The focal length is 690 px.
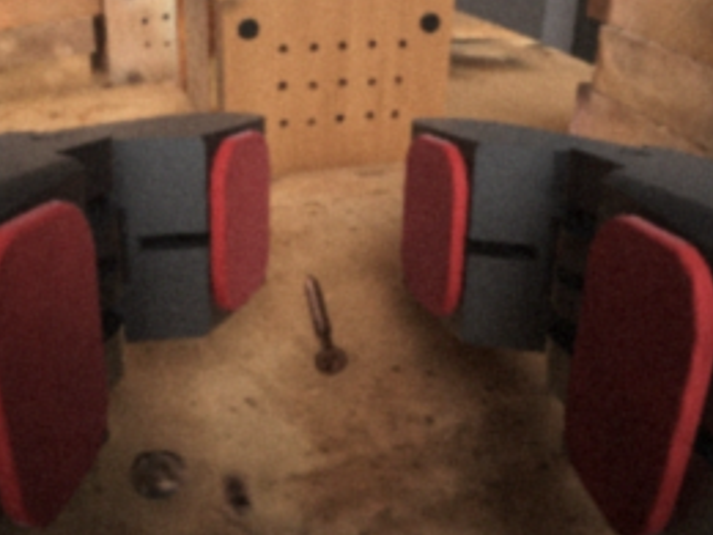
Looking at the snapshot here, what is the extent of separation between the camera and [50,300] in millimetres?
69

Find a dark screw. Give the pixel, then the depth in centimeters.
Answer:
(327, 360), 16.0 centimeters

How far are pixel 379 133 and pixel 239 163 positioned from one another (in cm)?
14.1

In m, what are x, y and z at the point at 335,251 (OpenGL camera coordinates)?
(-0.006, 0.005, -0.211)

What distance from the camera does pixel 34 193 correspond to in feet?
0.226

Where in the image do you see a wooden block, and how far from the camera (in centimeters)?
(78, 28), 32.9 centimeters

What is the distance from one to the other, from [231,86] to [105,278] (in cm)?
14.3

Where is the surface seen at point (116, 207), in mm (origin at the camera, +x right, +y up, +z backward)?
(-42, 11, -115)

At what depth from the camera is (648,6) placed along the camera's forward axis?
0.533ft

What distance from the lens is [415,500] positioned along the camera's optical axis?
13.1 centimetres

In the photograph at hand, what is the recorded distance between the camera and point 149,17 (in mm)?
337

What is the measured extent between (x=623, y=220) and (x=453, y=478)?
0.080 m

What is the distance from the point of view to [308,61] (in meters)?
0.238

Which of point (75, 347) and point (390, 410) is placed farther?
point (390, 410)

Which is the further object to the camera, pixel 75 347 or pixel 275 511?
pixel 275 511

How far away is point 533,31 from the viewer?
112.3 cm

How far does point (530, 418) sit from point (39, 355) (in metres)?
0.115

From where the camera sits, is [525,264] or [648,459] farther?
[525,264]

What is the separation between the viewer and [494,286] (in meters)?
0.125
